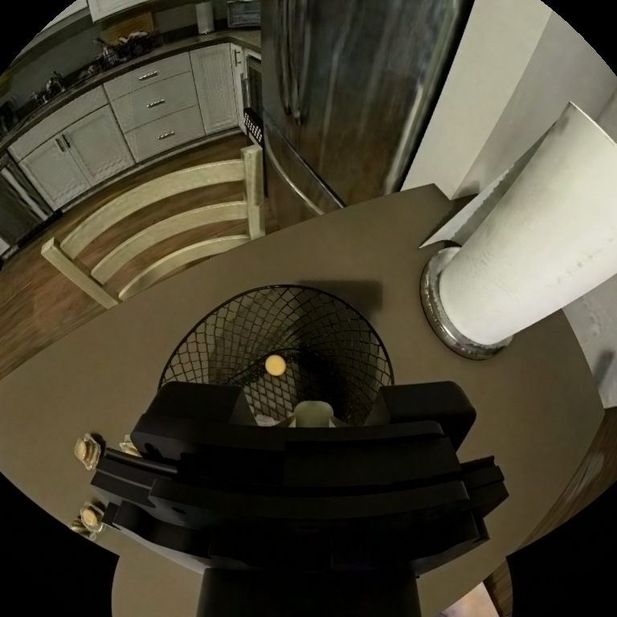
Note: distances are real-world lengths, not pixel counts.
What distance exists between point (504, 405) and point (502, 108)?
444mm

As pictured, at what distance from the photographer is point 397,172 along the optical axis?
1.698 ft

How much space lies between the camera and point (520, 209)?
170 millimetres

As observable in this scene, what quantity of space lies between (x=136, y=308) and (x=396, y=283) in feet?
1.212

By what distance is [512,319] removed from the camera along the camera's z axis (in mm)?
231

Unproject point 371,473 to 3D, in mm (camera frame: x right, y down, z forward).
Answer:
(10, 25, 35)

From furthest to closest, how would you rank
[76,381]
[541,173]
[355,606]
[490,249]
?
[76,381] → [490,249] → [541,173] → [355,606]

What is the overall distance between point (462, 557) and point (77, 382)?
1.954ft

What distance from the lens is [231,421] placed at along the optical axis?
46mm

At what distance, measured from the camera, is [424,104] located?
1.160 ft

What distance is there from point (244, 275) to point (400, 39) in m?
0.481

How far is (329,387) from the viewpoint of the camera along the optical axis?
298mm

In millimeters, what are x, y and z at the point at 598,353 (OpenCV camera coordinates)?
(1190, 186, 606)

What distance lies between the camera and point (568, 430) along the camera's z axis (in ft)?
0.897

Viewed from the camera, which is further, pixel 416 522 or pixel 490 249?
pixel 490 249

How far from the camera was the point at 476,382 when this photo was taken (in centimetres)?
30.7

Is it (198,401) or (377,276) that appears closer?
(198,401)
